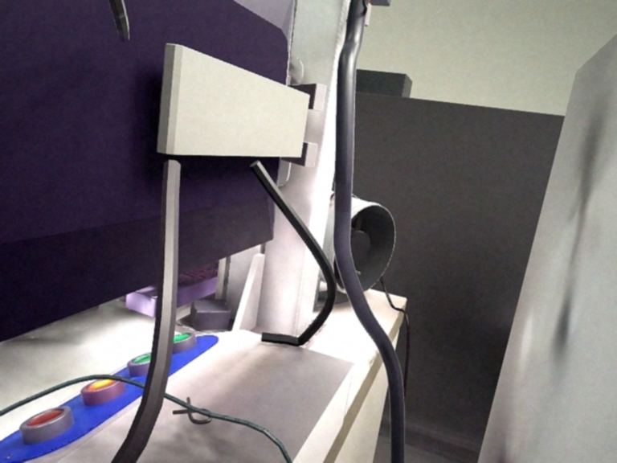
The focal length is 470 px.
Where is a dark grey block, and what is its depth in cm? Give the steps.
Position in the image: (218, 317)
Edge pixels: (190, 314), (230, 314)
Apparent size = 230 - 190 = 40 px
Real size ≈ 5.4 cm
Distance from the camera = focal length × real size / apparent size = 470 × 5.4 / 40 = 63.5 cm
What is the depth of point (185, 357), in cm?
41.5
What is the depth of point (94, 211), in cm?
25.1
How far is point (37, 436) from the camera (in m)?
0.294
